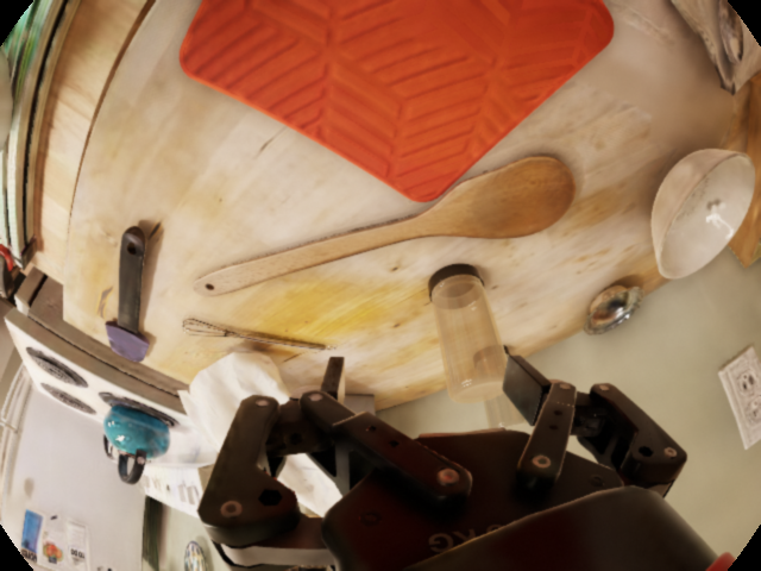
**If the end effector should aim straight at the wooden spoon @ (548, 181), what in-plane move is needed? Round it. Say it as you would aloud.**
right by nine centimetres, up by eleven centimetres

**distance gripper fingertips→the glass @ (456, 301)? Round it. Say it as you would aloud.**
eight centimetres

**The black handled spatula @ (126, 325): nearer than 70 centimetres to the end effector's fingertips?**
yes

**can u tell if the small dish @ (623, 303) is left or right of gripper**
right

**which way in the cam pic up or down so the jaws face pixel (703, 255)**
up

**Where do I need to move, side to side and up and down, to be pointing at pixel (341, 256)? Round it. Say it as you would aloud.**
left by five centimetres, up by five centimetres

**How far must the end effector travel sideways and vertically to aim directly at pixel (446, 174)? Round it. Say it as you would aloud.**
right by two centimetres, up by eleven centimetres

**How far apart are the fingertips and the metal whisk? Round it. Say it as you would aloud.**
twenty-one centimetres

